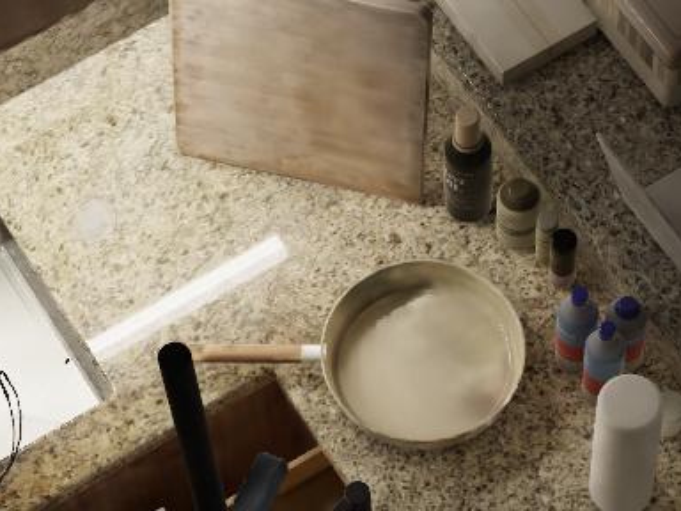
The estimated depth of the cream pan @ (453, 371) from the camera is 3.81 m.
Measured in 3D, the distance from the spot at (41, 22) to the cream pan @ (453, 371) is 0.81 m.
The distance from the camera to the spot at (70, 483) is 3.76 m.
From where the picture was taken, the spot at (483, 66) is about 3.91 m away.
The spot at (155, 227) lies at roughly 3.95 m from the camera.
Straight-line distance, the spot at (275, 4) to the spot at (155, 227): 0.43 m.
